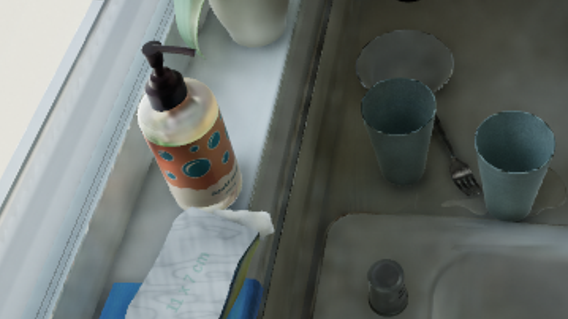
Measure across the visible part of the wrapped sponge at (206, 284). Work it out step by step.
Actual span ~ 7.0 cm
Edges: (156, 259), (235, 299)
Span in pixels = sqrt((235 - 156)**2 + (299 - 259)**2) = 89 px
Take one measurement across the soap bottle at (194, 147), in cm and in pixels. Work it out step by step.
Actual span ~ 5.9 cm
Edges: (158, 163), (227, 133)
Span in pixels = sqrt((227 - 158)**2 + (163 - 133)**2) = 75 px
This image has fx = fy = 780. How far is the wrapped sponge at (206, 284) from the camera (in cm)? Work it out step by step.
Distance = focal length * actual span / span in pixels = 780 * 7.0 / 89 = 61.3 cm
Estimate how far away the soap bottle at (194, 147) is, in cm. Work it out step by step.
Distance = focal length * actual span / span in pixels = 780 * 5.9 / 75 = 61.4 cm
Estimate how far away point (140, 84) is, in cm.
69.4
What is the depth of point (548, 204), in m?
0.96
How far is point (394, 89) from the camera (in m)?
0.95
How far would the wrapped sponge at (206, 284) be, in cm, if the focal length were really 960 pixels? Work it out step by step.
Distance = focal length * actual span / span in pixels = 960 * 7.0 / 89 = 75.5 cm
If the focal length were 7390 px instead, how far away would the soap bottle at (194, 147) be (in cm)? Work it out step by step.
Distance = focal length * actual span / span in pixels = 7390 * 5.9 / 75 = 581.3 cm
